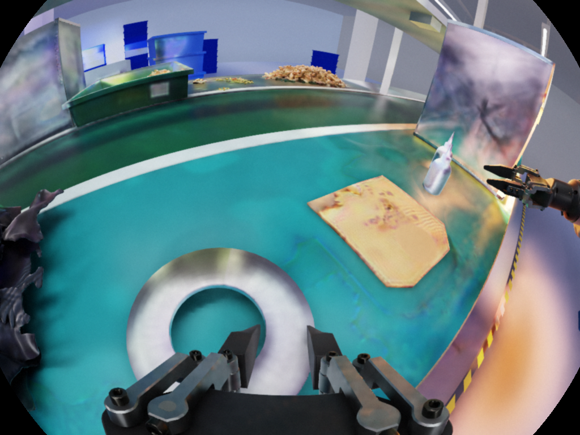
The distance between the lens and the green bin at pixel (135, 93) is 488 millimeters.
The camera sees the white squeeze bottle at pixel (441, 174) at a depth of 313 millimeters.
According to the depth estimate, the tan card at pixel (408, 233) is 259 millimeters from the camera.
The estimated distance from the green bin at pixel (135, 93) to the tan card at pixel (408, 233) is 760 millimeters.
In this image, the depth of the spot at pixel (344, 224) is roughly 257 millimeters.
